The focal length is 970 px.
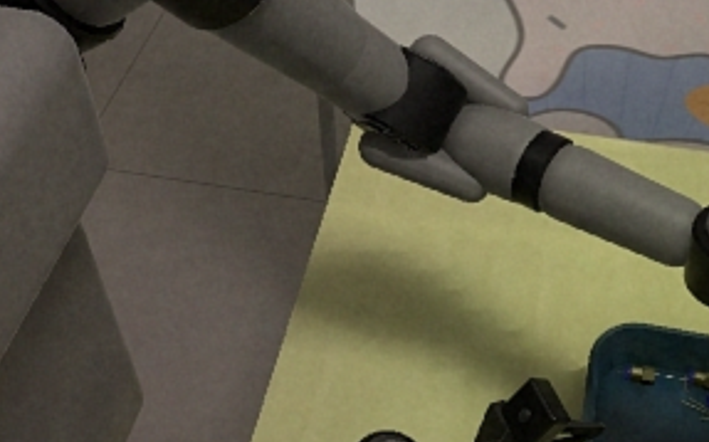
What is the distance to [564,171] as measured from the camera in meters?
0.71

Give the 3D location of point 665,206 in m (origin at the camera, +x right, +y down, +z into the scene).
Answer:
(0.225, -0.010, 0.679)

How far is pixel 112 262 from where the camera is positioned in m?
2.02

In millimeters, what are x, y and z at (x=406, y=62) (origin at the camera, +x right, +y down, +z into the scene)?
(40, -121, 742)

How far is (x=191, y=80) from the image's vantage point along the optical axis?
7.735 feet

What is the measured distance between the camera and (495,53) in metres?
1.15

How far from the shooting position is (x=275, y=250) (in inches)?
79.50

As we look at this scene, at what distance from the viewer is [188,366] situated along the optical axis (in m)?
1.85

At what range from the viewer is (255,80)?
2.35 meters

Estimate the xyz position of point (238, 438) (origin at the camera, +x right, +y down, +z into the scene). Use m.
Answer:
(-0.194, 0.375, 1.756)

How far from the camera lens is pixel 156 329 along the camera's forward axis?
1910 millimetres

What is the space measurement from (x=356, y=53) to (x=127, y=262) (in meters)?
1.40

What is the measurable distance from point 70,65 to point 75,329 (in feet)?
0.70

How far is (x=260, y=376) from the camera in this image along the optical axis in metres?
1.83
